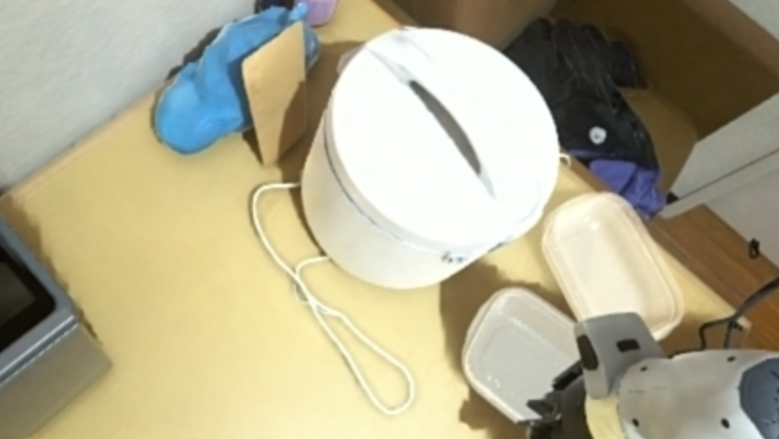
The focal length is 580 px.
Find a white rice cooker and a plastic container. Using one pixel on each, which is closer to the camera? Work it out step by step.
White rice cooker: pixel (377, 188), depth: about 57.0 cm
Plastic container: pixel (615, 243), depth: about 86.5 cm
Comparison: 57.0 < 86.5
Closer: white rice cooker
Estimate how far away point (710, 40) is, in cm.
135.1
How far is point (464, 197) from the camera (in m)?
0.587
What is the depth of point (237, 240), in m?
0.759
